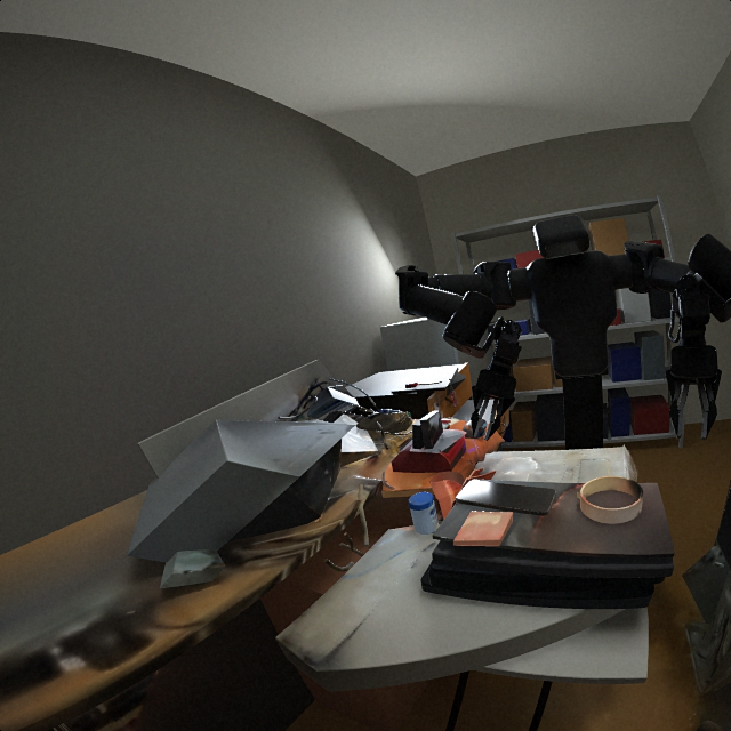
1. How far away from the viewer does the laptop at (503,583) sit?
39.0 cm
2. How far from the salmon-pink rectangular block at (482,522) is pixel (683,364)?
38.2 cm
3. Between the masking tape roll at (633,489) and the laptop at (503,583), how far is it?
24.9 cm
